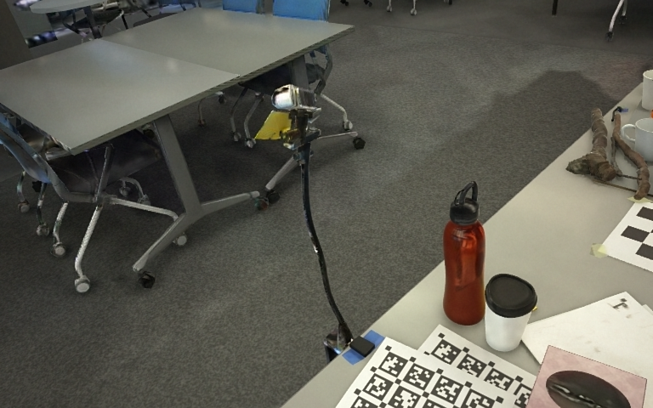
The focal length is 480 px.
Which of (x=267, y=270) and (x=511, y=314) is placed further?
(x=267, y=270)

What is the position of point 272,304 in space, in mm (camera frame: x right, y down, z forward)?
(-221, 413, 1971)

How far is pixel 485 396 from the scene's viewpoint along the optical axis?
0.720 meters

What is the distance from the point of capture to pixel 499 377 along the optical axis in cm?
74.4

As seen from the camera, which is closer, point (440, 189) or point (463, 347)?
point (463, 347)

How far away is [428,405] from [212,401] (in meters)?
1.124

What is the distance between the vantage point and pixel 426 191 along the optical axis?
8.147ft

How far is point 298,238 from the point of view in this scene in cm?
230.8

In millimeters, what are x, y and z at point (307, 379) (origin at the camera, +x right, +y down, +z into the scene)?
(-66, 605, 1657)

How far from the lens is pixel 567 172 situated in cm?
117.2

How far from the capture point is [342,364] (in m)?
0.806

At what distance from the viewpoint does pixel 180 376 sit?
5.710 ft

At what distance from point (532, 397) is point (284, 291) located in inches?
59.68

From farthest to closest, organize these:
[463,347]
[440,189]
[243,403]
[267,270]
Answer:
[440,189], [267,270], [243,403], [463,347]

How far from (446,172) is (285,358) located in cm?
138.9

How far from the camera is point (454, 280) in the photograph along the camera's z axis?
2.596ft

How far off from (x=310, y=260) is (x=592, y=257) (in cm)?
137.4
